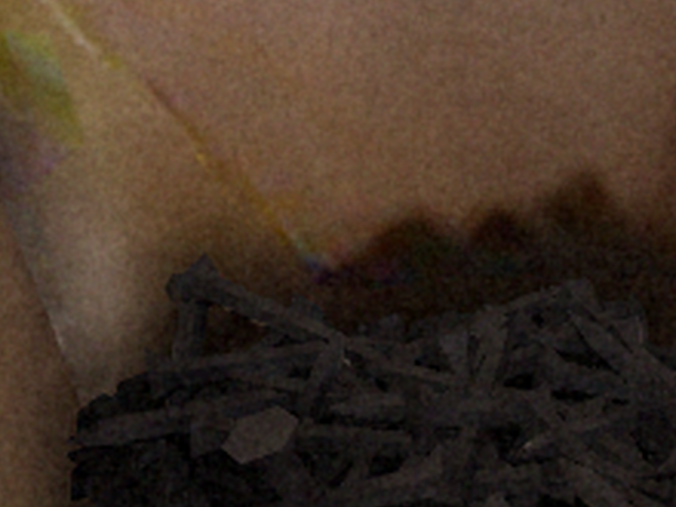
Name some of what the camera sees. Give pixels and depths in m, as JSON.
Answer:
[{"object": "pile containing dark screws", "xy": [195, 376], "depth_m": 0.125}]

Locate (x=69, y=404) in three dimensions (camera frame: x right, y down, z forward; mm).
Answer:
(-34, 20, 141)

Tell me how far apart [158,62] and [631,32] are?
0.190ft

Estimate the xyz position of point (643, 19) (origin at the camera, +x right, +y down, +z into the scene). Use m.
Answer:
(0.039, -0.030, 0.125)

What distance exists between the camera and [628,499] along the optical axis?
0.339 ft

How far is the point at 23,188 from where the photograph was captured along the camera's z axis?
128mm

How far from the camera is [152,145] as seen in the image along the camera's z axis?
0.131 m

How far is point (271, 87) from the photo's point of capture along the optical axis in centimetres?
13.3

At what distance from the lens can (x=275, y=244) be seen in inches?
5.64

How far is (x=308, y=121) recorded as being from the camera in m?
0.136

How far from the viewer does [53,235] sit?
0.133m

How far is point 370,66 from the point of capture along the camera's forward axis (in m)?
0.133
